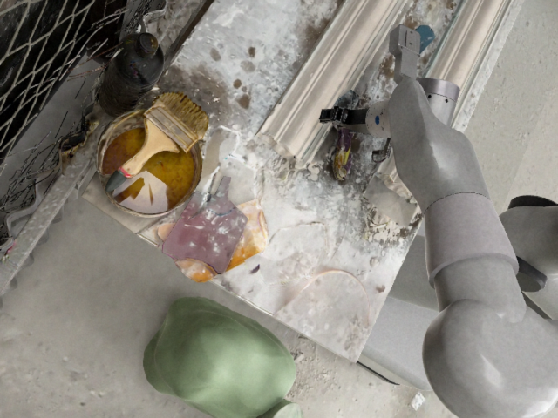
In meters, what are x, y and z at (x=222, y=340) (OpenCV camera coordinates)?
(-0.117, 0.275, 1.168)

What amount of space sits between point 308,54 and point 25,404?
113.0 cm

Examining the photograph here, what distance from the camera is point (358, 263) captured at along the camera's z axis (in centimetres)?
103.4

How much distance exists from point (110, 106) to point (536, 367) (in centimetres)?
74.5

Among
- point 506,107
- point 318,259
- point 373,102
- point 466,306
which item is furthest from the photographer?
point 506,107

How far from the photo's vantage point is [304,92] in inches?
40.18

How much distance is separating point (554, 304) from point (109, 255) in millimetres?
1127

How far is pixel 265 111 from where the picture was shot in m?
1.012

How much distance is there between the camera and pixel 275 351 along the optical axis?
3.973 feet

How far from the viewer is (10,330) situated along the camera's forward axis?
1458mm

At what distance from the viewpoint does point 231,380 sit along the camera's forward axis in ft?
3.814

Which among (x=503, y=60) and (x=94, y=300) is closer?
(x=94, y=300)

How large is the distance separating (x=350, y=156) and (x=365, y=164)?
0.052 meters

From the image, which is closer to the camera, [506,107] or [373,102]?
[373,102]

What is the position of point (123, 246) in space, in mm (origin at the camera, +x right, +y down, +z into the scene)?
(-442, 108, 1596)

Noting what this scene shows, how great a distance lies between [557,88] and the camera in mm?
2290

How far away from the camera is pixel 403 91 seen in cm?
71.1
